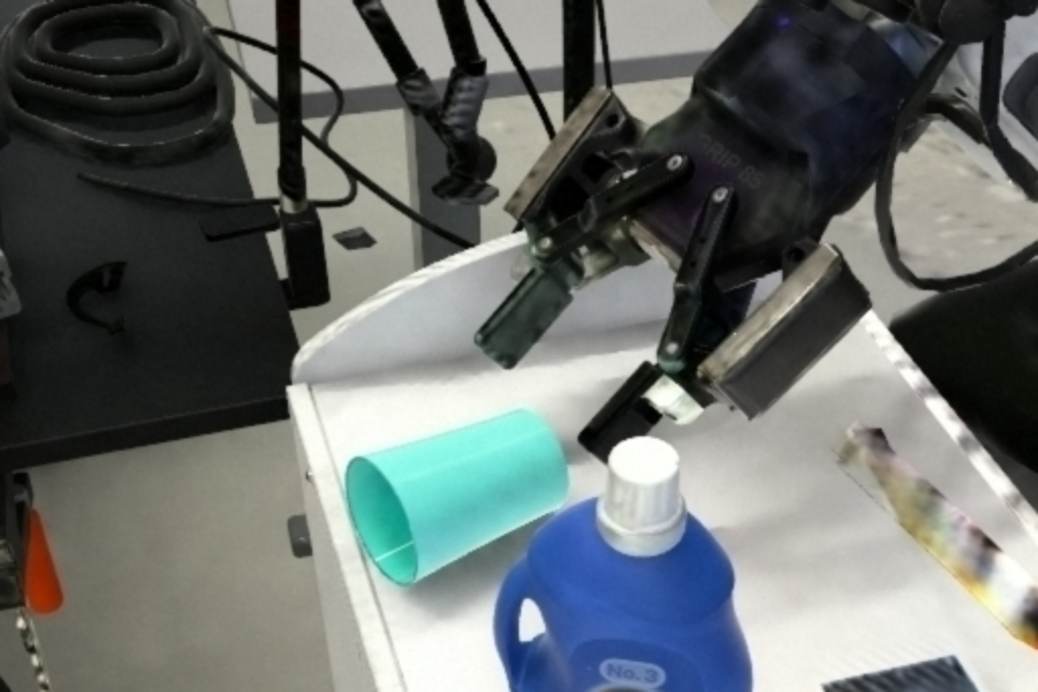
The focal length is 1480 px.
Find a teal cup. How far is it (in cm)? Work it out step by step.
Pixel: (469, 486)
Opposite edges: (357, 533), (555, 434)
Size in pixels = √((555 − 357)² + (533 − 434)²) = 221 px
Real size ≈ 8.1 cm
Depth = focal length × real size ÷ size in pixels = 1480 × 8.1 ÷ 221 = 54.2 cm
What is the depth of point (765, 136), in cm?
50.8
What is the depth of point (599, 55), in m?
1.26
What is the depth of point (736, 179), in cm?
51.9
